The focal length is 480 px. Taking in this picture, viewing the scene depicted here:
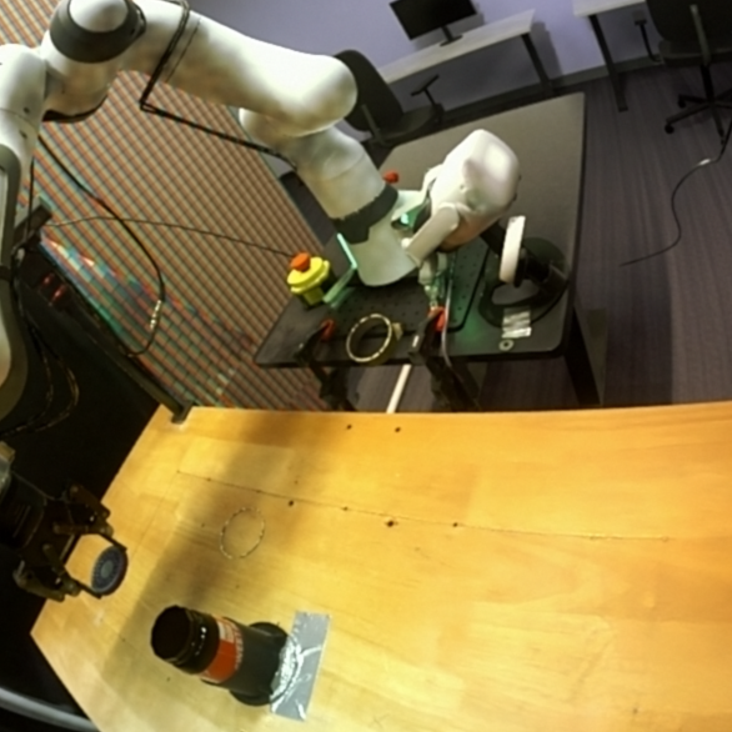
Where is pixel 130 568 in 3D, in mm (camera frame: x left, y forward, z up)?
(390, 680, -345)

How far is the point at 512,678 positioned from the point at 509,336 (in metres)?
0.431

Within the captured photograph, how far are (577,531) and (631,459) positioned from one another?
89mm

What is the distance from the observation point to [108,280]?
1169 millimetres

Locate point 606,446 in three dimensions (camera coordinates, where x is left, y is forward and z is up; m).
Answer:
(-0.242, 0.435, -0.085)

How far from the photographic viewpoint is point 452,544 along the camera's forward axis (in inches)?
18.08

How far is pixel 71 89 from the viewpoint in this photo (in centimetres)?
41.7

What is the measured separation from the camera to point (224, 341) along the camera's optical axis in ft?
4.920

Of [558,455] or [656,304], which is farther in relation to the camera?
[656,304]

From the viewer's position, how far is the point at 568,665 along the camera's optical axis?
32.0 cm

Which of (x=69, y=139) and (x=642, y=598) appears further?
(x=69, y=139)

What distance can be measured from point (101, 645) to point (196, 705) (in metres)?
0.255

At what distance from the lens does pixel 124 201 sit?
1.195 m

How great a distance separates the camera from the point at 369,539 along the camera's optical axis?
1.689 feet

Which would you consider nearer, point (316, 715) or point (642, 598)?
point (642, 598)

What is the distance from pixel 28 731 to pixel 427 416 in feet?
3.498

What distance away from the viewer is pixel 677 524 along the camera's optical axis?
345mm
